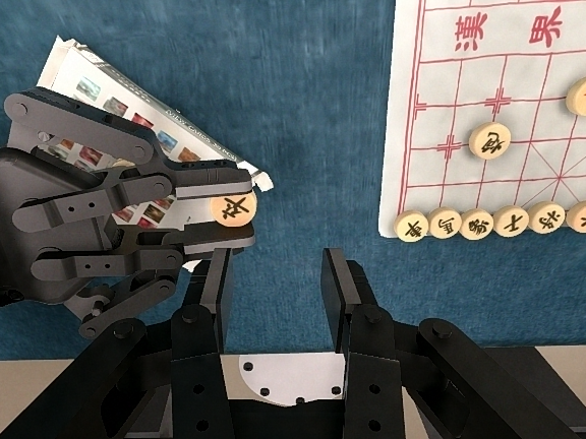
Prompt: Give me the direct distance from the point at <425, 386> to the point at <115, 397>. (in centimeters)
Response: 9.1 cm

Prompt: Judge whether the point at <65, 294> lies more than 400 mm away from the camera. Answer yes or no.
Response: No

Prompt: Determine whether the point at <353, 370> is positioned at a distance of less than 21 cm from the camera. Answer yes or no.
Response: Yes

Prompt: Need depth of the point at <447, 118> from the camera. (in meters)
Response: 0.275 m

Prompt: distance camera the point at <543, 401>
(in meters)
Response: 0.476 m

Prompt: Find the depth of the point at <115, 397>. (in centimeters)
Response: 10.7 cm

